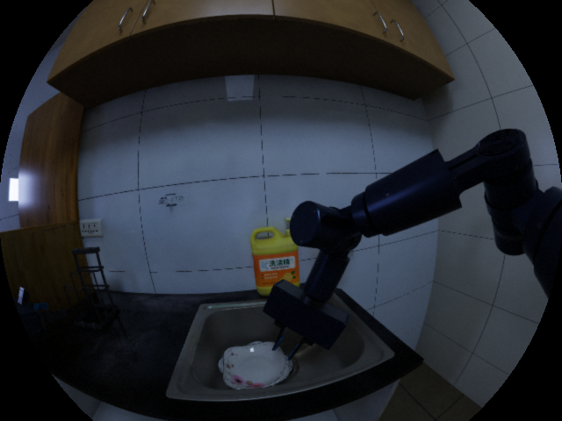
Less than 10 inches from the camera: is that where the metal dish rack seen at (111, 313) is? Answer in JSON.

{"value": false}

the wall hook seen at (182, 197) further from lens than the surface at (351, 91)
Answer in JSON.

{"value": false}

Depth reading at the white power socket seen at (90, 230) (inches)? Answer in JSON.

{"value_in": 20.1}

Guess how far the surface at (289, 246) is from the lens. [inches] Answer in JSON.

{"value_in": 22.8}

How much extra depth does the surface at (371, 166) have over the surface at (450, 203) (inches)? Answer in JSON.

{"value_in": 22.3}

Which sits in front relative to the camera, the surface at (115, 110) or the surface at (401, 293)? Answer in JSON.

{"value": "surface at (115, 110)"}

